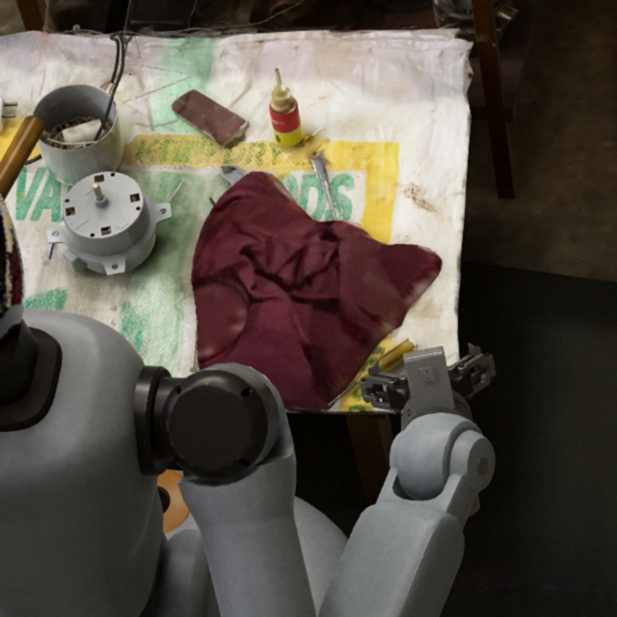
Of the grey motor at column 129, row 232 and point column 77, row 612, which has the smaller depth?

point column 77, row 612

Range to the maroon rag at column 259, row 310? (Unit: metres) Leave out the unit.

2.63

dist the grey motor at column 129, row 232 to the maroon rag at column 259, row 310? (Unit: metres) Leave out the unit.

0.19

Is point column 97, row 540 out past 4.2 metres from the camera? Write 1 for yes and 0 for no.

0

How far does point column 260, row 508 sit from point column 406, row 307? (Unit: metres) Leave out the unit.

0.67

quick q: point column 413, row 548 under 4.2 metres from the cam? Write 1 for yes and 0 for no.

1

